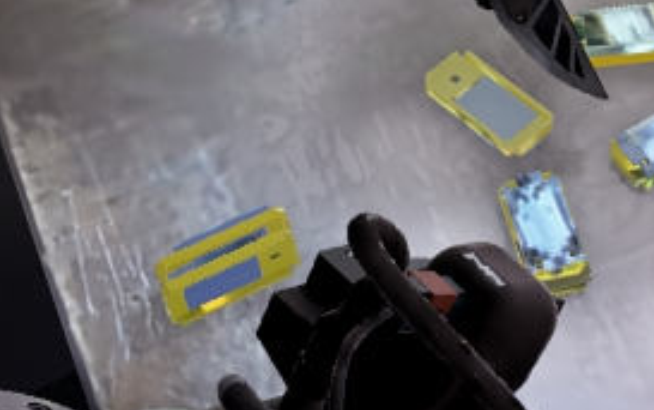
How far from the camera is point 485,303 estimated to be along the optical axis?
54.5cm

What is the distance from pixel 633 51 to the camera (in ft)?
3.437

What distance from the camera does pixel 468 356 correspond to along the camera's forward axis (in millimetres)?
498

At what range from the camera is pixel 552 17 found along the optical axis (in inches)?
38.42

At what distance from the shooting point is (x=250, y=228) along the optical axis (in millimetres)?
988

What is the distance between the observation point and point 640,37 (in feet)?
3.433

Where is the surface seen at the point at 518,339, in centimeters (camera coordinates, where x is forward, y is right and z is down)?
(55.2, 4.7, 3.3)

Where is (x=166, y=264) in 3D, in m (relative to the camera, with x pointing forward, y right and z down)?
(0.982, -0.069, 0.026)

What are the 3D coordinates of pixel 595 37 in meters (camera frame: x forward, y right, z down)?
(1.049, 0.125, -0.078)

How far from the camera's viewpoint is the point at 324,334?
20.48 inches

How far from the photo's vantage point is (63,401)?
1794mm

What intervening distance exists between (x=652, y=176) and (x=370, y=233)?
53.1 cm

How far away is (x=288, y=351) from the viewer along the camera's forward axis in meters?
0.639
